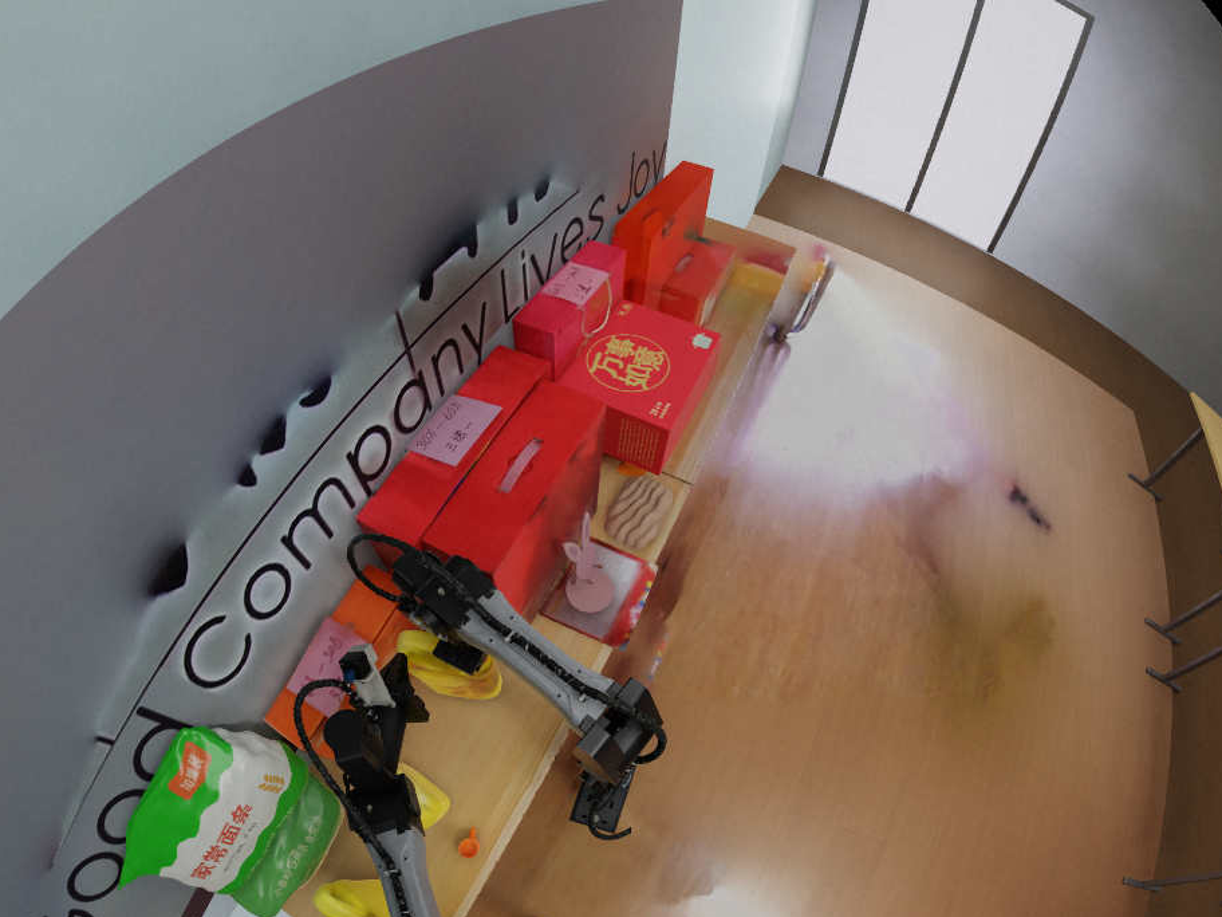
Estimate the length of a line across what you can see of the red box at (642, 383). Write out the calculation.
Actual size ≈ 27.0 cm
Edge pixels: (581, 351), (693, 410)
Apparent size = √((693 − 581)² + (410 − 351)²) = 127 px
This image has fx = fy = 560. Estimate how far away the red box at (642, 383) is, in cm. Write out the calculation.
Distance from the camera = focal length × actual size / apparent size = 560 × 27.0 / 127 = 119.1 cm
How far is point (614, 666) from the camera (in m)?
1.727
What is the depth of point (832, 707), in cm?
164.6
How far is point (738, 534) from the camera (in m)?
1.978
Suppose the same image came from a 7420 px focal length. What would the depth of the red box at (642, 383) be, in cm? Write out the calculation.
Distance from the camera = focal length × actual size / apparent size = 7420 × 27.0 / 127 = 1577.5 cm
